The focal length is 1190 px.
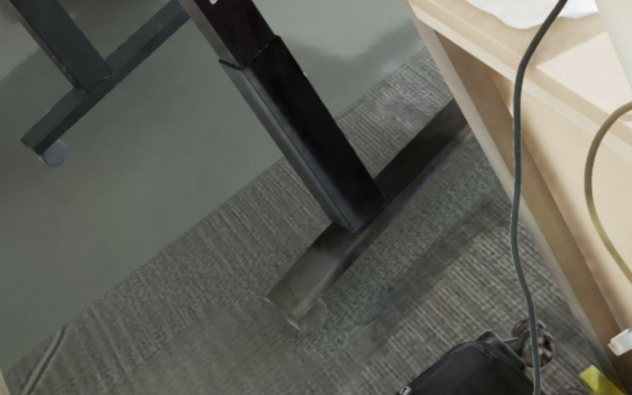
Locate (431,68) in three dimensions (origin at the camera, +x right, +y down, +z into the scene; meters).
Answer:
(0.228, -0.254, 2.329)

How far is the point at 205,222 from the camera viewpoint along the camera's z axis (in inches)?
92.07

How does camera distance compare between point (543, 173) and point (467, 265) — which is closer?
point (543, 173)

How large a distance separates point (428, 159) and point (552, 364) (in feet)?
1.503

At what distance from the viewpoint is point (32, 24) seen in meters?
2.592

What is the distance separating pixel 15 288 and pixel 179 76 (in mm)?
617

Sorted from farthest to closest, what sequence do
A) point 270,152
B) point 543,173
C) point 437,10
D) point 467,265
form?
1. point 270,152
2. point 467,265
3. point 543,173
4. point 437,10

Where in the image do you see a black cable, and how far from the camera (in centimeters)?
(517, 140), 97.5 centimeters

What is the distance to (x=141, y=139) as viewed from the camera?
2659 millimetres

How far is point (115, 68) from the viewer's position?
2741 mm

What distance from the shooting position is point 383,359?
187.1 cm

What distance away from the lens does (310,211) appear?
220.7 cm

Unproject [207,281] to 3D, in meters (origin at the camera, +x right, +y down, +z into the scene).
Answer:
(-0.197, 0.155, 2.210)

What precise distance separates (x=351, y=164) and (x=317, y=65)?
2.188ft

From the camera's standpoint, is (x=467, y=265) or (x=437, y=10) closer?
(x=437, y=10)

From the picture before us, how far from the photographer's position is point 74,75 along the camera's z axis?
268.4 cm

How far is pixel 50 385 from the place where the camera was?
2224 mm

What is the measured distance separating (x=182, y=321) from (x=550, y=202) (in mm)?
985
